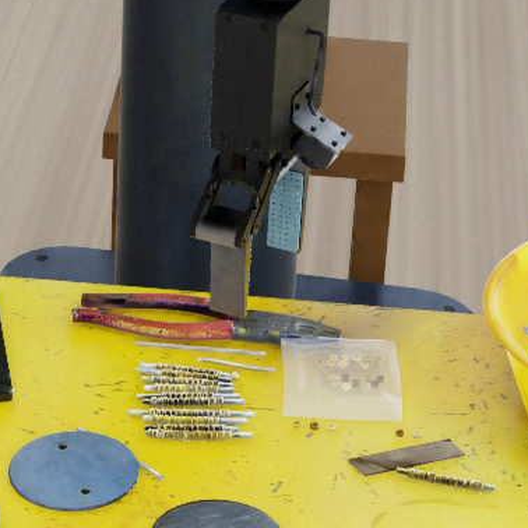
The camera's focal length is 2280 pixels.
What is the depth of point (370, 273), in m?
2.32
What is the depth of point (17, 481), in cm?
152.3
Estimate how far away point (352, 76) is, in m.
2.40
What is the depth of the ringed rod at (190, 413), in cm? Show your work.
Real size ≈ 8.8 cm
Edges: (128, 412), (254, 415)
Size in the image = √((254 - 128)² + (415 - 412)²) = 126 px
Depth = focal length · real size / size in the image = 2280 · 8.8 / 126 = 159.2 cm
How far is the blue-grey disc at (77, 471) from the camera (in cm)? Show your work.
Real size ≈ 8.8 cm
Edges: (8, 471), (139, 471)
Size in the image = 139 - 8 = 131 px
Depth = focal length · real size / size in the image = 2280 · 8.8 / 131 = 153.2 cm
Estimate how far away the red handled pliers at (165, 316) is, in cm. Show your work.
Real size ≈ 18.8 cm
Edges: (71, 312), (322, 323)
Size in the image = √((322 - 71)² + (323 - 312)²) = 251 px
Depth = focal length · real size / size in the image = 2280 · 18.8 / 251 = 170.8 cm
